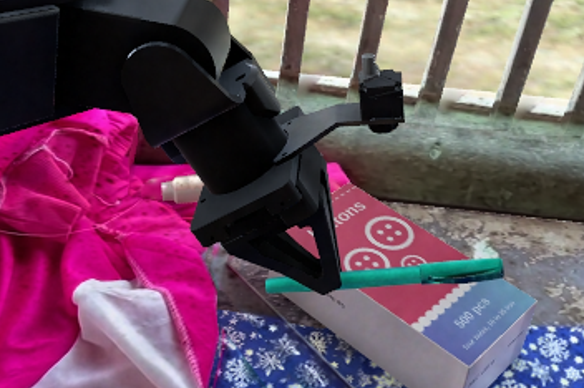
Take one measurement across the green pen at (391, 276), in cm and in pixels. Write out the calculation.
Real span ≈ 5.1 cm
Endpoints: (341, 280), (421, 274)
Span in the image = √((421 − 341)² + (280 − 274)²) = 80 px
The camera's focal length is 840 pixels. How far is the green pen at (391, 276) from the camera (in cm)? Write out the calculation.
Distance from the camera = focal length × real span / span in the image = 840 × 5.1 / 80 = 53.5 cm
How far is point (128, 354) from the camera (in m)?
0.562
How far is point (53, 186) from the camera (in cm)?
63.6
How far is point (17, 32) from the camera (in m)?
0.406
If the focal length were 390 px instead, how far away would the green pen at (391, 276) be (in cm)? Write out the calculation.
Distance from the camera = focal length × real span / span in the image = 390 × 5.1 / 80 = 24.9 cm
